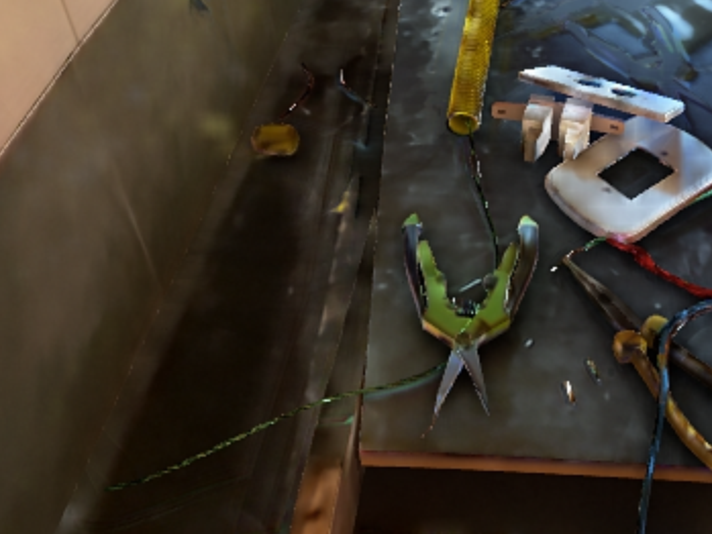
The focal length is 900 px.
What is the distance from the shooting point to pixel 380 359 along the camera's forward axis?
53.6 centimetres

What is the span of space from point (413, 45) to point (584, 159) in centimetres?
20.7

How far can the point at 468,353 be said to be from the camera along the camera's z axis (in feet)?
1.70

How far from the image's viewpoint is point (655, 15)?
29.69 inches

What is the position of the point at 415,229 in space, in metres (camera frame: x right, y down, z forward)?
(0.039, -0.025, 0.586)

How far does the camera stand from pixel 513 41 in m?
0.74

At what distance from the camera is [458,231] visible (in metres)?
0.60

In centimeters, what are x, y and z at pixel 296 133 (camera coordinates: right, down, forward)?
(-5.0, -11.7, 78.8)

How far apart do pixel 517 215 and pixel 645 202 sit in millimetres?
87

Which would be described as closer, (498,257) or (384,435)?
(384,435)

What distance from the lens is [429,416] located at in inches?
19.96

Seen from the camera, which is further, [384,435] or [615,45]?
[615,45]

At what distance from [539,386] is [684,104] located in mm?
292

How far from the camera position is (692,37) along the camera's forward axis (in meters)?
0.73

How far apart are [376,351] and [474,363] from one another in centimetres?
6.2

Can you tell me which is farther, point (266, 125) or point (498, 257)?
point (266, 125)

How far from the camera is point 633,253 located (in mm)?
561
